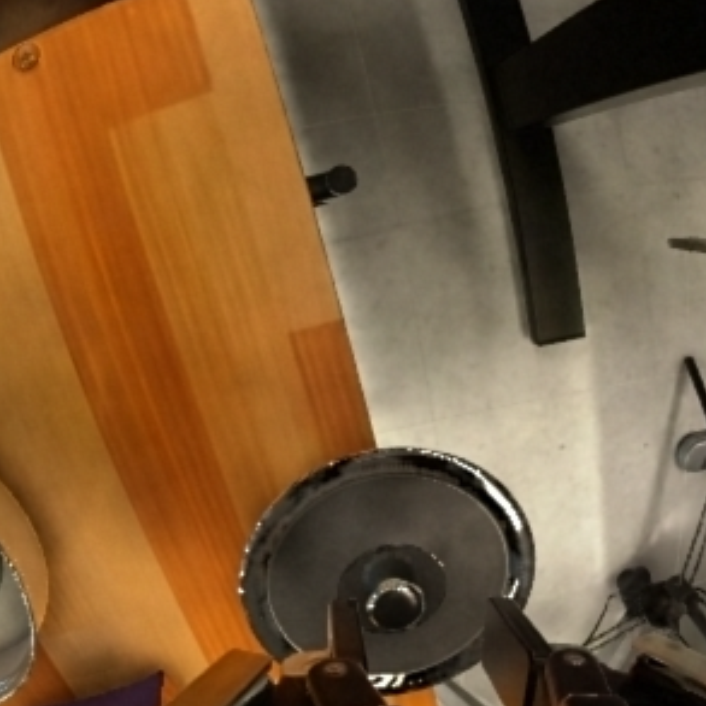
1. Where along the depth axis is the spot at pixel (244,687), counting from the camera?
91 millimetres
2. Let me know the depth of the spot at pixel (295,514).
174 millimetres
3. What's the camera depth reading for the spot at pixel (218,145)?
151 millimetres
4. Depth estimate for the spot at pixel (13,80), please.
140 millimetres
